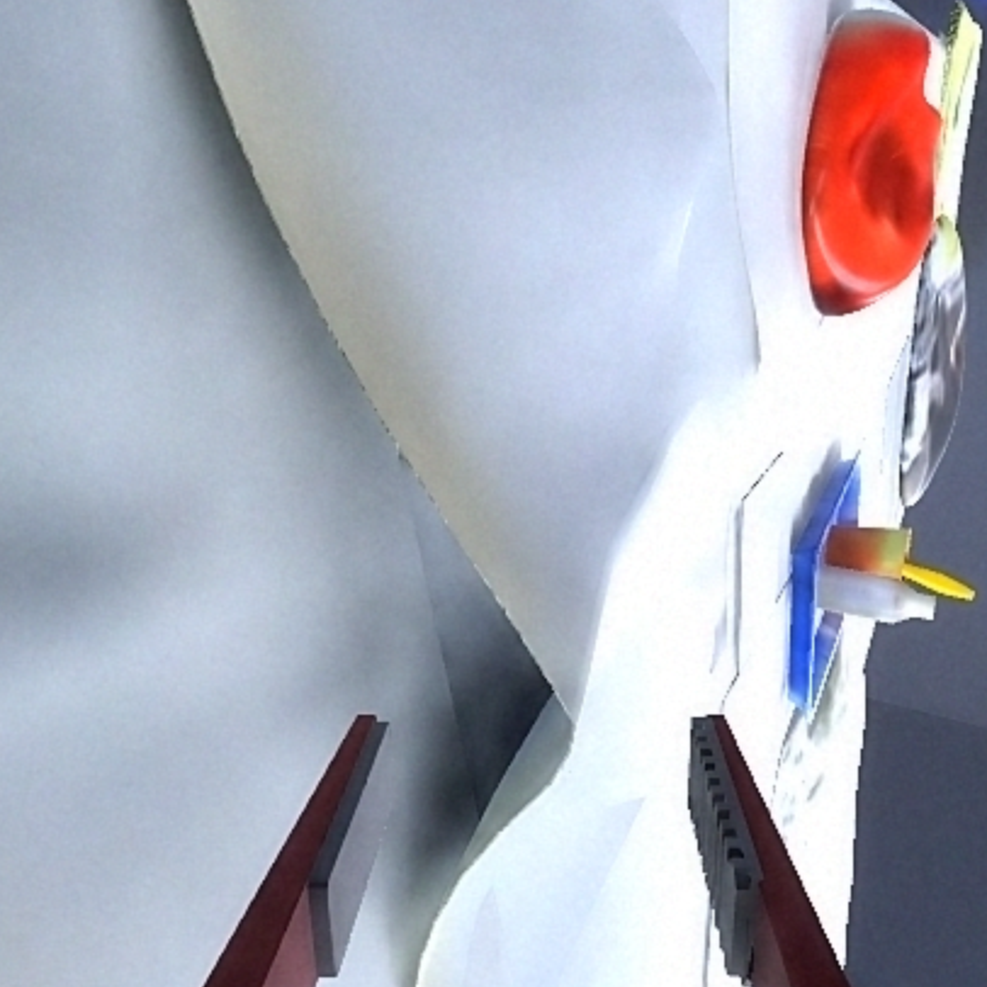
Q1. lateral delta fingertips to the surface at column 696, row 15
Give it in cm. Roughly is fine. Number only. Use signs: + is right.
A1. 7

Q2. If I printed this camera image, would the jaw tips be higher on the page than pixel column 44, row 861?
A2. yes

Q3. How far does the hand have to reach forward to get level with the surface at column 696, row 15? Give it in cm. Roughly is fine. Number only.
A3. 25

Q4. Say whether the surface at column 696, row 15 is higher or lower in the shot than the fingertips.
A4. higher

